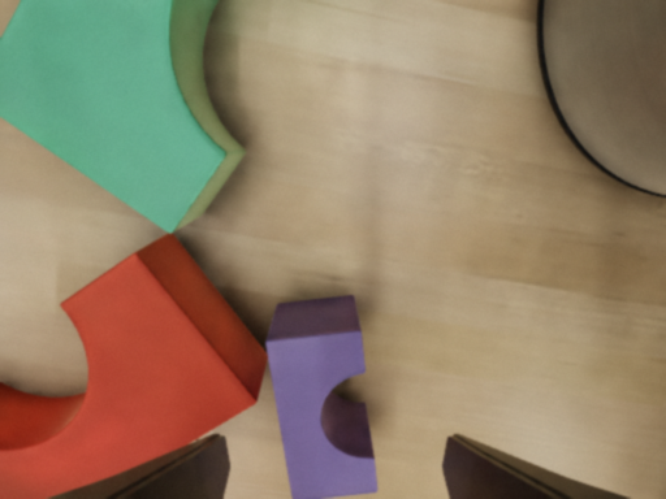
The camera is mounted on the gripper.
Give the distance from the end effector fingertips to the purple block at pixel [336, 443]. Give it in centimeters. 7.8 centimeters
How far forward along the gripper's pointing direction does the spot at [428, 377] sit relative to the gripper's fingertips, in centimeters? 8.6 centimeters
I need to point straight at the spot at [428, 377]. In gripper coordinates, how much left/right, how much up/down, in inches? 1.8 inches to the right / 2.4 inches down
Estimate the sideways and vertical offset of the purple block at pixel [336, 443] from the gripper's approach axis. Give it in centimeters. 0.1 centimeters to the right / 6.1 centimeters down
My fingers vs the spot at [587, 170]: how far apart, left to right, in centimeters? 10.8 centimeters to the right
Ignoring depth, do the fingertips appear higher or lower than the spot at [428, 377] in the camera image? lower
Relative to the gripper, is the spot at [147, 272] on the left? yes
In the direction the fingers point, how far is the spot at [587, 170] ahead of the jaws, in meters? 0.108 meters
